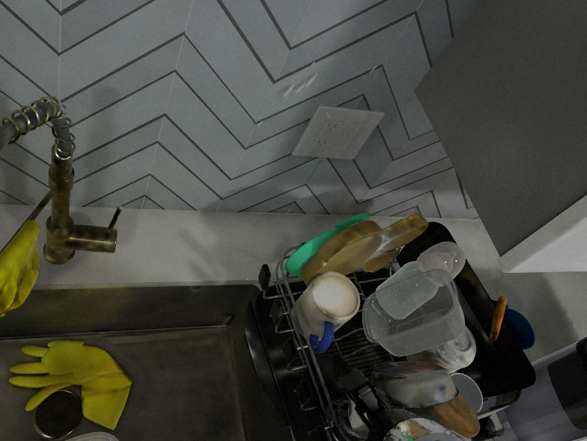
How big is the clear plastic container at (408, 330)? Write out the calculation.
True size ≈ 15.4 cm
Edges: (364, 331), (458, 299)
Apparent size = √((458 − 364)² + (331 − 299)²) = 99 px
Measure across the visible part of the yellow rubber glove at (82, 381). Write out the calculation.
True size ≈ 21.6 cm
Edges: (13, 366), (128, 392)
Apparent size = √((128 − 13)² + (392 − 366)²) = 118 px
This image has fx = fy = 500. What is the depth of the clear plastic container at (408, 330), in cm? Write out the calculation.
Depth = focal length × true size ÷ apparent size = 500 × 15.4 ÷ 99 = 77.8 cm
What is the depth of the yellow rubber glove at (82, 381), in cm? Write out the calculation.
Depth = focal length × true size ÷ apparent size = 500 × 21.6 ÷ 118 = 91.5 cm
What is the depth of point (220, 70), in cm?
71.0
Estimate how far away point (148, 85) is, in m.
0.709
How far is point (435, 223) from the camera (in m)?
0.929
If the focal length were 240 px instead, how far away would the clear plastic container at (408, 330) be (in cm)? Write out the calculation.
Depth = focal length × true size ÷ apparent size = 240 × 15.4 ÷ 99 = 37.3 cm
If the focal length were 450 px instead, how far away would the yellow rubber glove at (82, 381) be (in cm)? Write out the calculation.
Depth = focal length × true size ÷ apparent size = 450 × 21.6 ÷ 118 = 82.4 cm
